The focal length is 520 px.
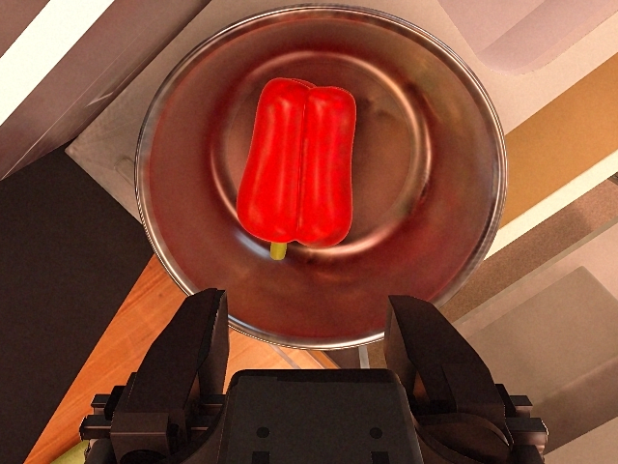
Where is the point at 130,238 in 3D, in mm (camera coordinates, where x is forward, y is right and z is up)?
(210, -73, -3)

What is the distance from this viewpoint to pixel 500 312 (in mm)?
643

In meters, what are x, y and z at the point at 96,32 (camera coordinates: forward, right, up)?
(0.113, -0.047, 0.044)

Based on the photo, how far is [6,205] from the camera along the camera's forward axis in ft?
0.543

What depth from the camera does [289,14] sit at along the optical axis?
14.4cm

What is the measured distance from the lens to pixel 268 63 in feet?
0.631

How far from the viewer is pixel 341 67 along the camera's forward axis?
7.62 inches

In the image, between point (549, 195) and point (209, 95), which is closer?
point (209, 95)

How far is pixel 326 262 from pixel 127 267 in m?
0.081

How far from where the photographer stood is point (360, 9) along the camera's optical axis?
14.3 centimetres

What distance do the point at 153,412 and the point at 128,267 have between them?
0.102m

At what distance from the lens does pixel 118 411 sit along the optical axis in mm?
106

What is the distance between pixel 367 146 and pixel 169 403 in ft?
0.433

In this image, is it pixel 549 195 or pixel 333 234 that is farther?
pixel 549 195

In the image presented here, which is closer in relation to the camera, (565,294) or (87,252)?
(87,252)

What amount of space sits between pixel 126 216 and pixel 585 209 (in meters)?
0.757

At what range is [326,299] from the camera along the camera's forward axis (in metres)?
0.209
